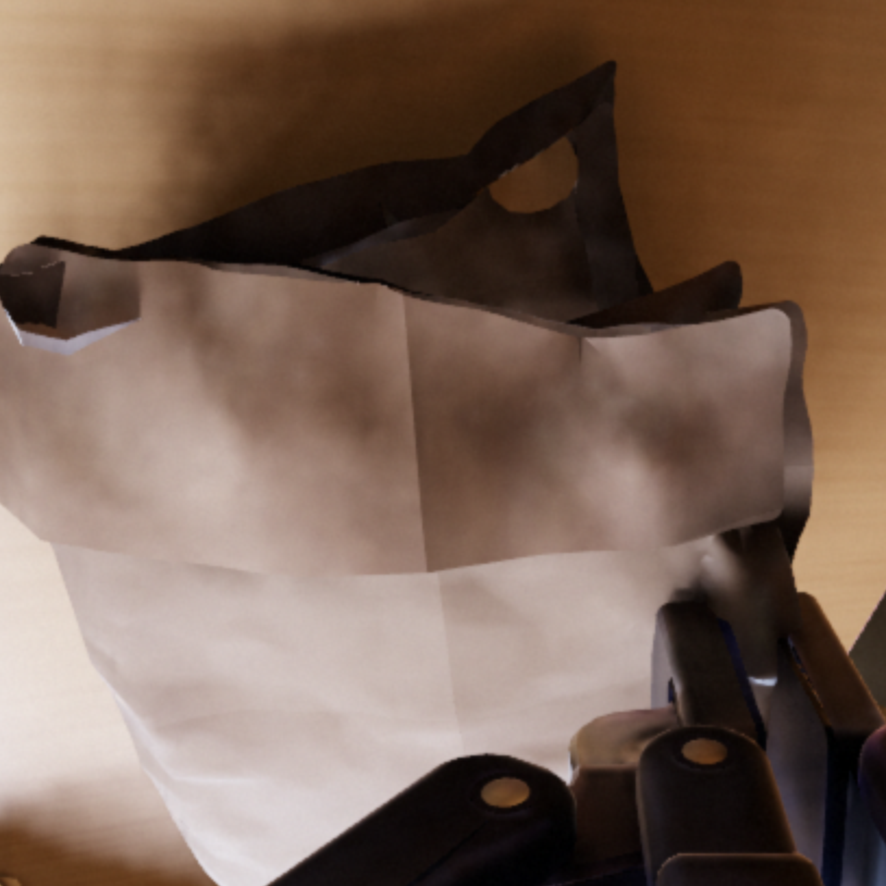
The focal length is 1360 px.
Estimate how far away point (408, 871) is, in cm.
10.5
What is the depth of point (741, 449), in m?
0.144
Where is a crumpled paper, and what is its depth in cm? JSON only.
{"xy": [255, 499], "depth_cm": 13.7}
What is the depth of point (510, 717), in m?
0.169
